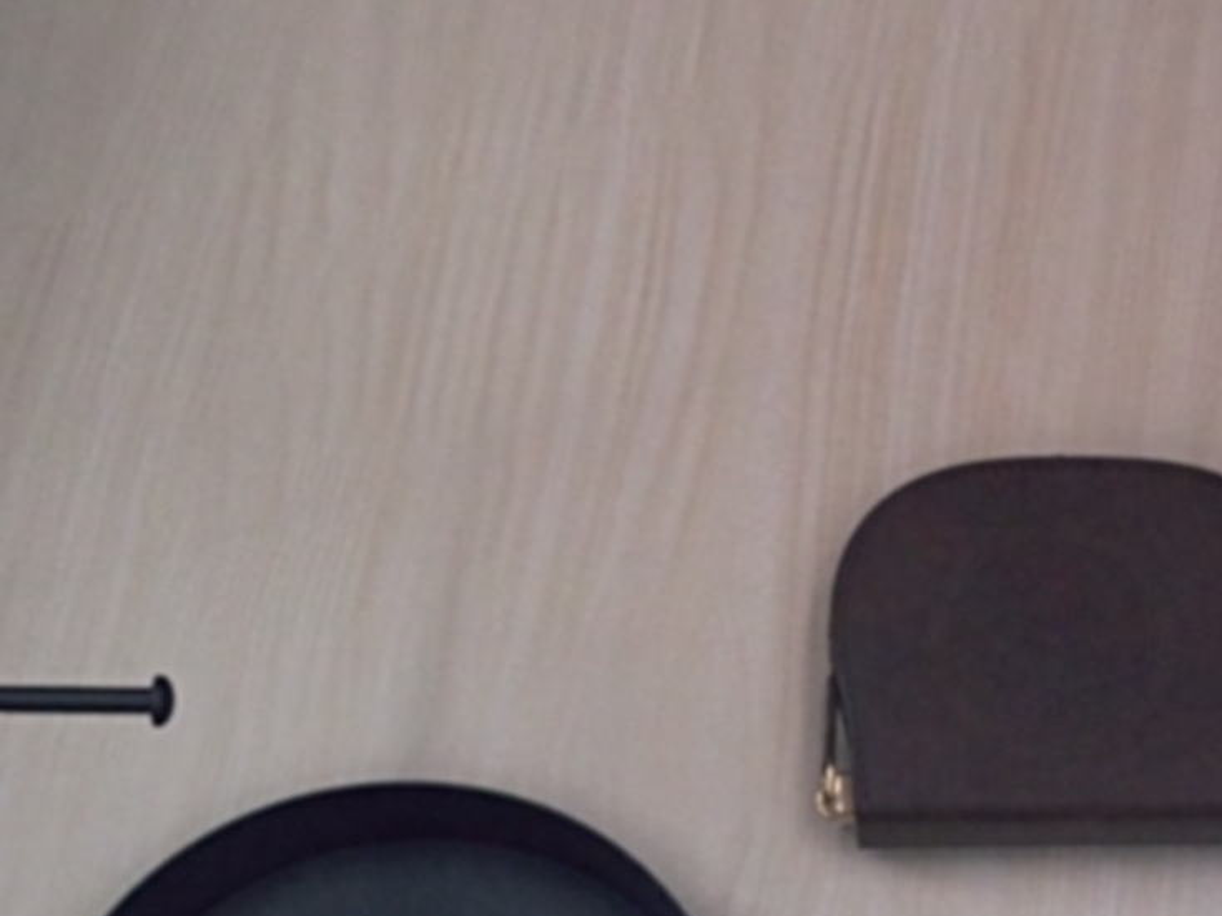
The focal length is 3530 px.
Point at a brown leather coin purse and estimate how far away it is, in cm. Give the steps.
Position in the image: (1054, 722)
Endpoints: (1065, 455), (1069, 847)
Span in the image = √((1069 - 1065)² + (847 - 455)²) = 392 px
True span ≈ 9.0 cm
Distance from the camera = focal length × true span / span in the image = 3530 × 9.0 / 392 = 81.0 cm
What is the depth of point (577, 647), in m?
0.81
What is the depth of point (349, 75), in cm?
89.0
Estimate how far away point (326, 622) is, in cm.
81.4
